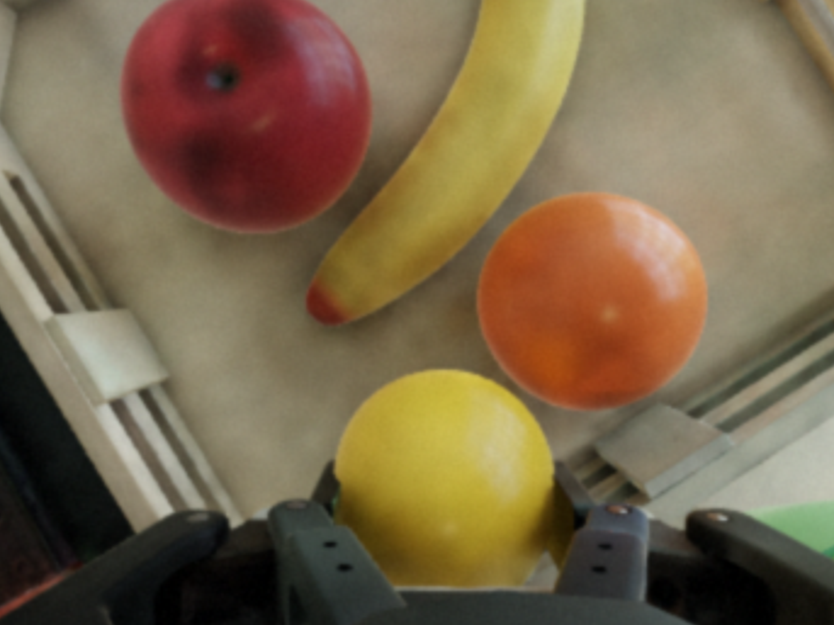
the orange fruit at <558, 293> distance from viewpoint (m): 0.169
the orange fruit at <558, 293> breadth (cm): 6.6
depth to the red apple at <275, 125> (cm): 16.2
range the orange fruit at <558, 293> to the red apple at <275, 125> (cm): 8.9
